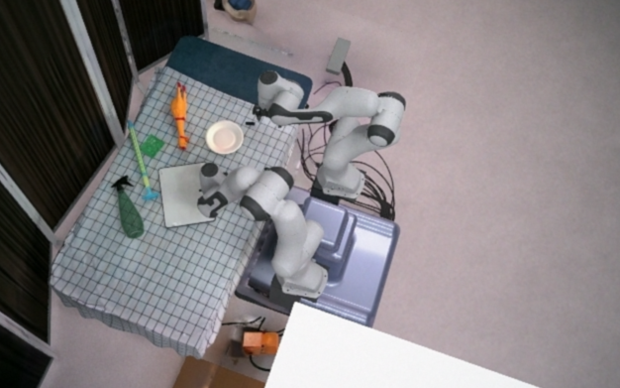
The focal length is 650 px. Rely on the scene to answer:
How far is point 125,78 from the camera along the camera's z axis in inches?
144.53

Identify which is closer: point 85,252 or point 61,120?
point 85,252

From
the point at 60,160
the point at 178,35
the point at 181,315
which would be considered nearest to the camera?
the point at 181,315

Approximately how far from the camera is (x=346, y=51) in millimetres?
4145

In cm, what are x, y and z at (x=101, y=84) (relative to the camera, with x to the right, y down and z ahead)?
(-102.4, -53.5, 317.8)

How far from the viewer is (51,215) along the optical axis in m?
3.36

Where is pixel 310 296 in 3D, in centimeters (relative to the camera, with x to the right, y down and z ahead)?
(0.2, 43.5, 276.2)

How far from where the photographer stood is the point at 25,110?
2701 mm

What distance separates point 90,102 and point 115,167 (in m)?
0.46

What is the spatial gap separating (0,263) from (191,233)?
2.556ft

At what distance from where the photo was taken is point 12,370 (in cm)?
277.9

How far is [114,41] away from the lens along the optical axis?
11.060 feet

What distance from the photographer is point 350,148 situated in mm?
2593

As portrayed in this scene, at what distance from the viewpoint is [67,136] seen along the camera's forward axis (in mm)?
3133

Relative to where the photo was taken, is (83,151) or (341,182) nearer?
(341,182)

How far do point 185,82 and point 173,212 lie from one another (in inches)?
26.85

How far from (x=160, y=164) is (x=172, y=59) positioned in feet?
1.90
